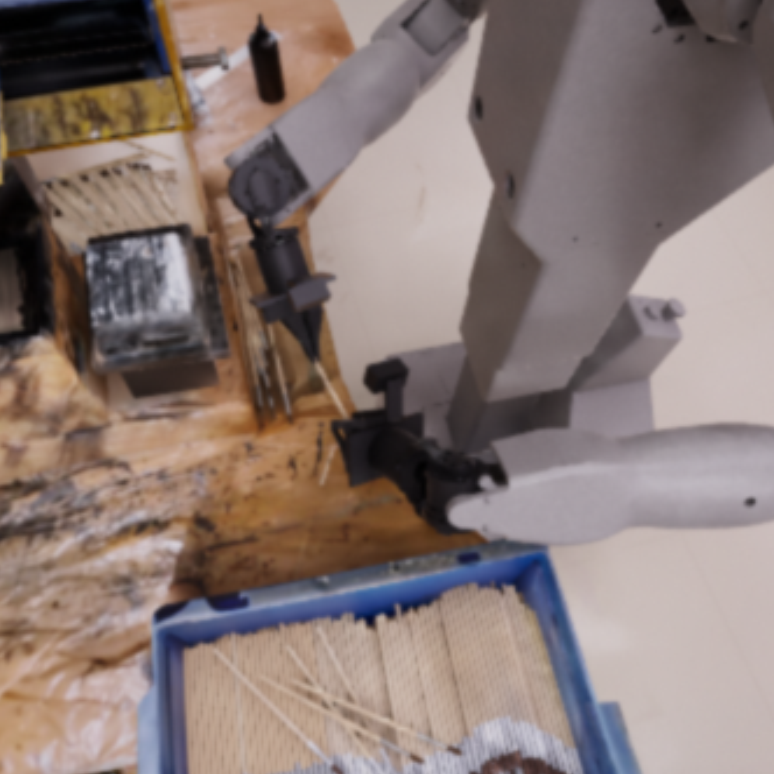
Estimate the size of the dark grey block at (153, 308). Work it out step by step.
True size ≈ 20.5 cm
Edges: (141, 228), (167, 393)
Size in pixels = √((167 - 141)² + (393 - 228)²) = 167 px
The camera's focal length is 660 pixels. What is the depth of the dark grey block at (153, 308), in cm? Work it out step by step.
Distance = focal length · true size / size in pixels = 660 · 20.5 / 167 = 81.0 cm
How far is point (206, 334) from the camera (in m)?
0.747
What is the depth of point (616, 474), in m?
0.616
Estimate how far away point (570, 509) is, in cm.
62.7
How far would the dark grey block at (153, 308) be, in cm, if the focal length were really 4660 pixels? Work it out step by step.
Distance = focal length · true size / size in pixels = 4660 · 20.5 / 167 = 572.0 cm
